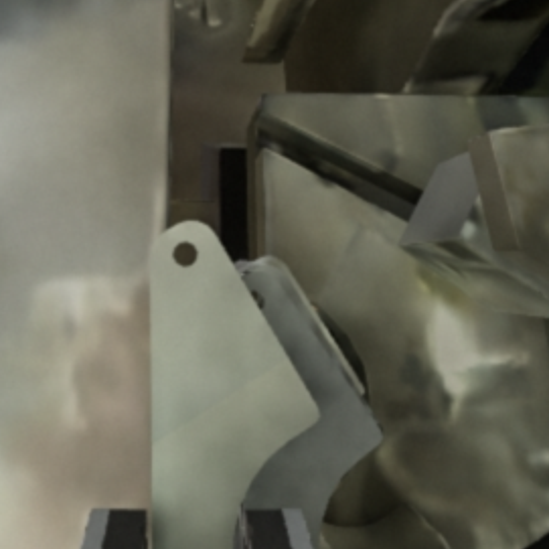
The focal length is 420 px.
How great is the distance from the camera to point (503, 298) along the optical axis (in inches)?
8.94

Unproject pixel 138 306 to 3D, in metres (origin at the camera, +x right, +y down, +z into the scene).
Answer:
(-0.057, 0.012, 0.175)

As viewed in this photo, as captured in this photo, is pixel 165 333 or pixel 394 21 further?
pixel 394 21

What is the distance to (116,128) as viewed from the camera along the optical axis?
0.561 ft

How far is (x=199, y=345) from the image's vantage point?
129mm

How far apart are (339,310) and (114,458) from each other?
0.125 m

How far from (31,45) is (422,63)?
0.201 m

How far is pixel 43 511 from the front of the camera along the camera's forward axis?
0.168m

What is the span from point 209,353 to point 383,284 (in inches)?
5.32

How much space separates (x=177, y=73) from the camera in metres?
0.955

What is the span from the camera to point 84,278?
0.170 m

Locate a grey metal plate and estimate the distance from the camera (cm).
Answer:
(236, 387), 13.1 cm

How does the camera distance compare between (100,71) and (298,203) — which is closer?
(100,71)

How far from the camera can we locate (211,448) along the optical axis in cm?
13.0

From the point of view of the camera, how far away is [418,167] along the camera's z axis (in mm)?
246

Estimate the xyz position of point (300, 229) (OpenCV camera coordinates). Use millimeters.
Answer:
(12, -26, 232)

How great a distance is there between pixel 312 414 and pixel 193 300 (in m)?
0.045
